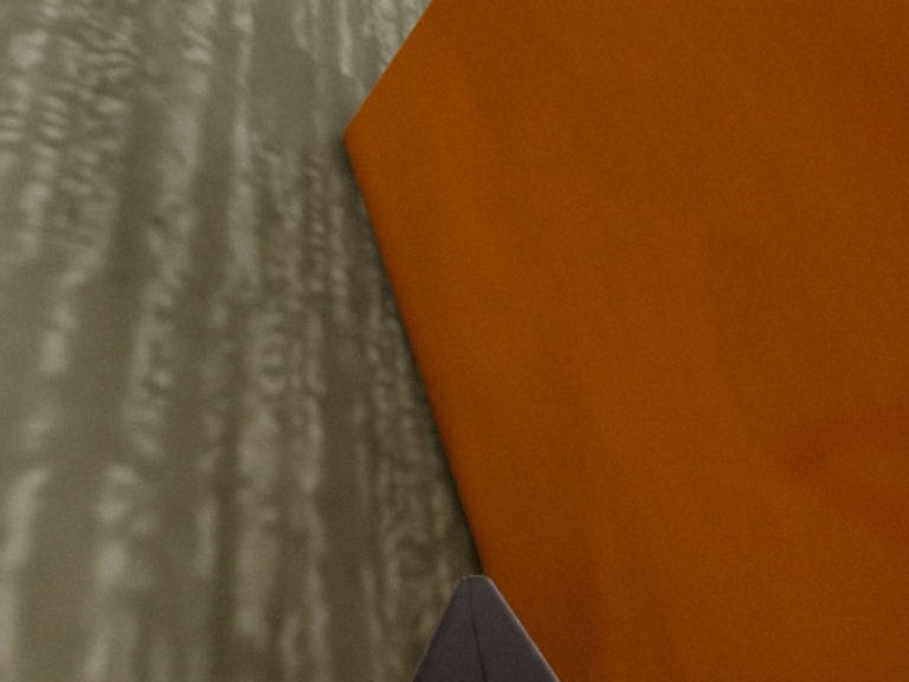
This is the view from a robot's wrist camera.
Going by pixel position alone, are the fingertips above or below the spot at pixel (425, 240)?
Below.
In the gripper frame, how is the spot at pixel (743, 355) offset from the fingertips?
56 millimeters right / 27 millimeters up / 40 millimeters forward.
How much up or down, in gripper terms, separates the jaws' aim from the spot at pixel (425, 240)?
42 millimeters up.
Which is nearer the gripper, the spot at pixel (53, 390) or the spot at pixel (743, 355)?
The spot at pixel (743, 355).
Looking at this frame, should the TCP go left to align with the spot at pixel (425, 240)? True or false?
True.
